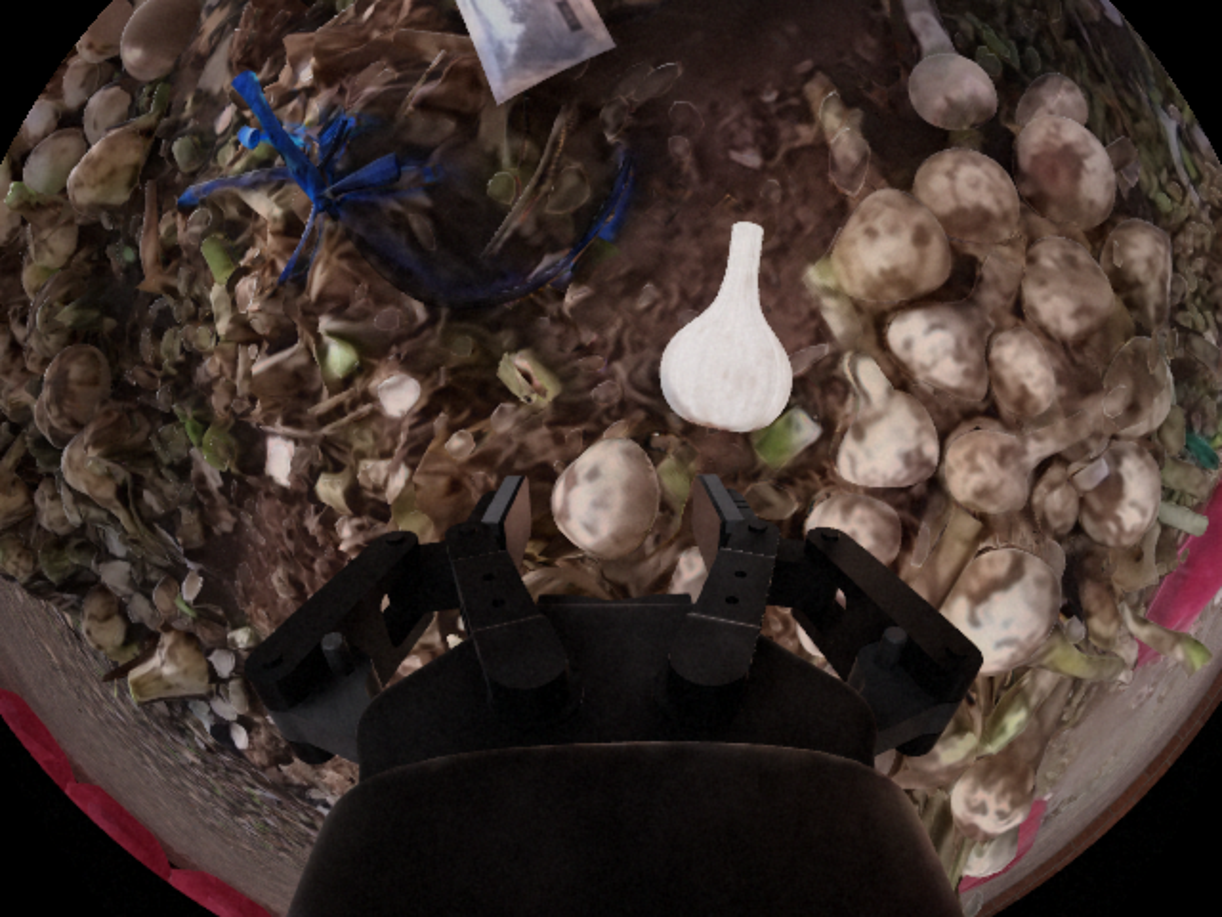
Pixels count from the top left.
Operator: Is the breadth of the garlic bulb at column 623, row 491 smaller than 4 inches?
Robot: Yes.
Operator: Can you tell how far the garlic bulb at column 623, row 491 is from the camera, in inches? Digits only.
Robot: 6.0
